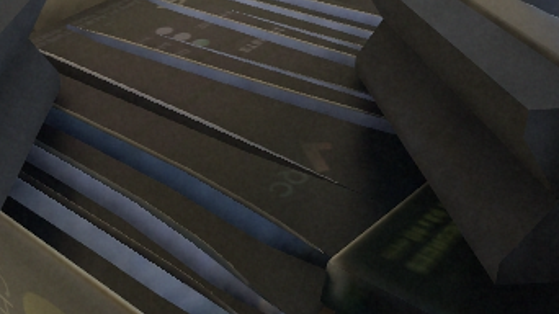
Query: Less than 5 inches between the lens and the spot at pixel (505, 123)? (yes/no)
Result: yes
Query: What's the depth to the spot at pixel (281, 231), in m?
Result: 0.082 metres or so.
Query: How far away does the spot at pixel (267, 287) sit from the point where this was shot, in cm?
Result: Around 7.7 centimetres.
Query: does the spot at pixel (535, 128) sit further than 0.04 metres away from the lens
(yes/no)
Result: yes
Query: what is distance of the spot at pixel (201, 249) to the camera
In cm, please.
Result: I'd estimate 7.9 centimetres.
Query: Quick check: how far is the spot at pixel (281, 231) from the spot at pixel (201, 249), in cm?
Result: I'd say 1.1 centimetres.
